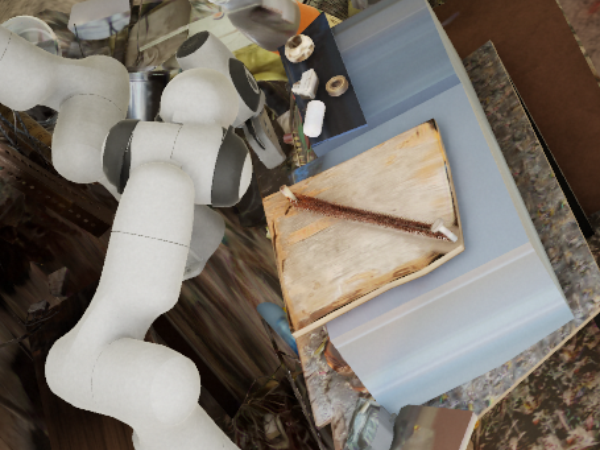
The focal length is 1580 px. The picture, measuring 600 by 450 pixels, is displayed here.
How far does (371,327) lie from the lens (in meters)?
2.204

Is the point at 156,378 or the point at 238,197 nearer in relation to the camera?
the point at 156,378

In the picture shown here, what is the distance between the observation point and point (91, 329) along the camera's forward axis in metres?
2.163

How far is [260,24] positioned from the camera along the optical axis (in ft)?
8.844

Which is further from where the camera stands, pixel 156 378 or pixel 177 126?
pixel 177 126

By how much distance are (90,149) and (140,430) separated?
58.0 centimetres

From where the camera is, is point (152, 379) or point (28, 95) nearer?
point (152, 379)

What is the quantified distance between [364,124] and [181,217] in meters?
0.412

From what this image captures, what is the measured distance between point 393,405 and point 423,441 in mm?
83

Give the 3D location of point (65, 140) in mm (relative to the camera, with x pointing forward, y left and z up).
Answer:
(2551, 381, 137)

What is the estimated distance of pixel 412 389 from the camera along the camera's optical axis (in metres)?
2.298

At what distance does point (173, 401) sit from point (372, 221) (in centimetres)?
41.0

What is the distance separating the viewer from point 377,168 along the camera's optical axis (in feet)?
7.800

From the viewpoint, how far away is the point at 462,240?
86.51 inches

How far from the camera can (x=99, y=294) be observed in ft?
7.094

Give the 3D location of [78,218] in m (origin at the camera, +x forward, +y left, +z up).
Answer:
(2.977, 0.419, 0.012)

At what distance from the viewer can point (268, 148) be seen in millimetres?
2729
